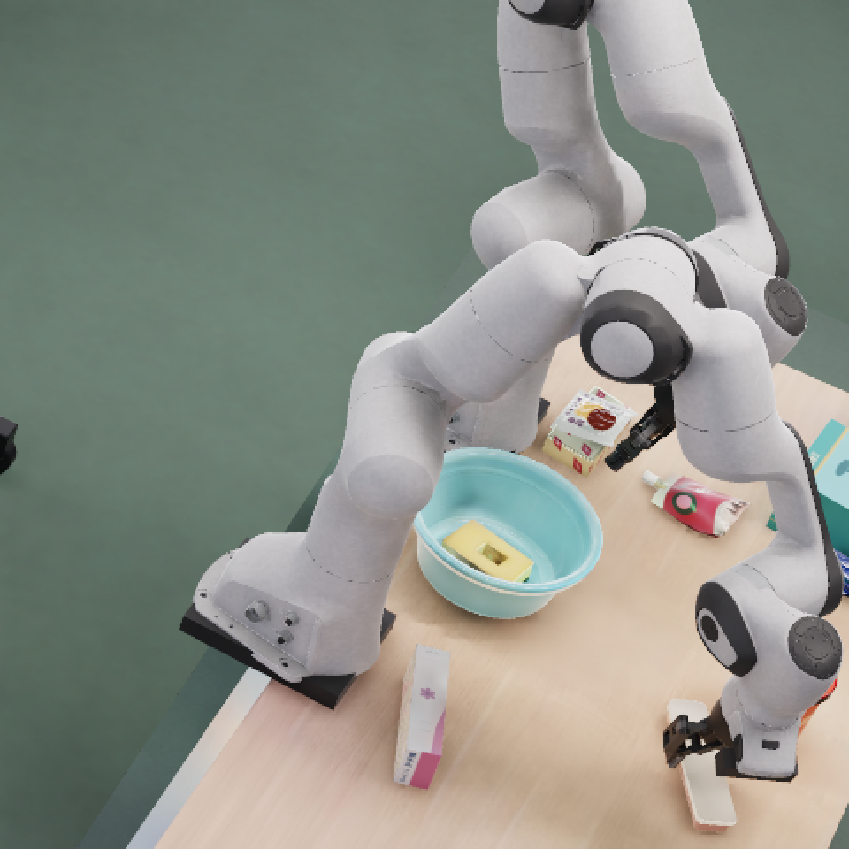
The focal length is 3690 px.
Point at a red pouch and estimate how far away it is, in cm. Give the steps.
Position in the image: (726, 510)
Endpoints: (658, 490), (733, 521)
Apparent size = sqrt((733 - 658)**2 + (521 - 490)**2) = 81 px
Physical size ~ 10.5 cm
Distance = focal length * physical size / apparent size = 3690 * 10.5 / 81 = 478.3 cm
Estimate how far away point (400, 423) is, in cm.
400.5
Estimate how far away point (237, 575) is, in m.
4.23
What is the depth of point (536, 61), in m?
4.36
